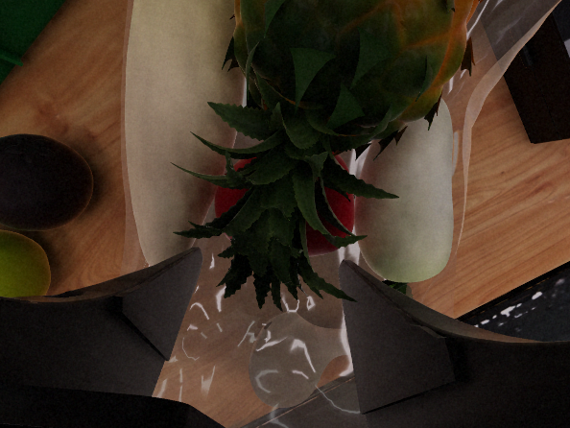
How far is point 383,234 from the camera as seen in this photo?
131 mm

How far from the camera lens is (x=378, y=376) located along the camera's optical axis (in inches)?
3.60

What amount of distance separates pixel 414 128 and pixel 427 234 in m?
0.055

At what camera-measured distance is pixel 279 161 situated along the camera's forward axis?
88 millimetres

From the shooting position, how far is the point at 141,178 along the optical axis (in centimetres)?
12.6

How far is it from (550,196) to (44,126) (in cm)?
36.6

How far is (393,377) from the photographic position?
8.1cm

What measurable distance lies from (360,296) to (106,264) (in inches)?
7.47

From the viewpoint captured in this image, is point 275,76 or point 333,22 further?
point 275,76

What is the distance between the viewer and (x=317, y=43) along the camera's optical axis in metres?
0.080

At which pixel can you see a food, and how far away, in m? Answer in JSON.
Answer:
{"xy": [337, 68], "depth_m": 0.085}

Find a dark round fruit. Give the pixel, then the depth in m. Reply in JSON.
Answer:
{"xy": [12, 178], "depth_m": 0.130}

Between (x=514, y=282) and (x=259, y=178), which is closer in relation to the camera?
(x=259, y=178)

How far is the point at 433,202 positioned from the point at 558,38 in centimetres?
11.3

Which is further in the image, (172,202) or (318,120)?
(172,202)

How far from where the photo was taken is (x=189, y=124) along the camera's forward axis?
0.121 m

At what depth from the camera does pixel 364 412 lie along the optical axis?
0.103 m

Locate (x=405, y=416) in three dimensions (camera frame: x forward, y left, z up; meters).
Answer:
(0.077, -0.036, -0.061)

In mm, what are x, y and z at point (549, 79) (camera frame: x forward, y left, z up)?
(150, -151, 78)
